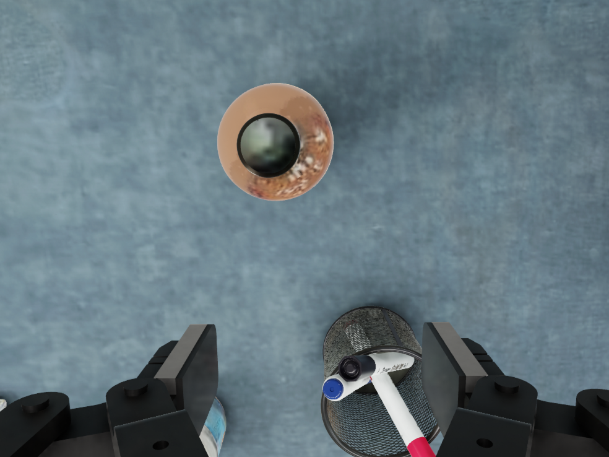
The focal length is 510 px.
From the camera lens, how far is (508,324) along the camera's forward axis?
447 millimetres

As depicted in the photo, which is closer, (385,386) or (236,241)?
(385,386)

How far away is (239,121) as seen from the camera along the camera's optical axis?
25.9 cm

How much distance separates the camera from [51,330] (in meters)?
0.454

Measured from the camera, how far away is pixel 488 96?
412 mm

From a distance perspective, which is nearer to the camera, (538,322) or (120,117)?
(120,117)

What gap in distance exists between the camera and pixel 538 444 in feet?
0.331

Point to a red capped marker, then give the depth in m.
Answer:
(388,397), 0.379 m

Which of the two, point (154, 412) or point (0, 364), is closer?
point (154, 412)

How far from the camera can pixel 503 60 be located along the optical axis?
0.406 m

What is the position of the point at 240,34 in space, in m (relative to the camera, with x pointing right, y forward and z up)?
(-0.051, 0.405, 0.154)

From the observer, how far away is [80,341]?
455 mm

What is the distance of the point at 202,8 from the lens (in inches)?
15.83

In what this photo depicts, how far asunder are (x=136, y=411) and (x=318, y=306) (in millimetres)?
351

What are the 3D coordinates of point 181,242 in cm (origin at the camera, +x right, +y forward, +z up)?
(-10.5, 43.7, -1.2)

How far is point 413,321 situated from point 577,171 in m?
0.185

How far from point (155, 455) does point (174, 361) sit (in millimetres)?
47

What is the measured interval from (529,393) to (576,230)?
1.235 feet
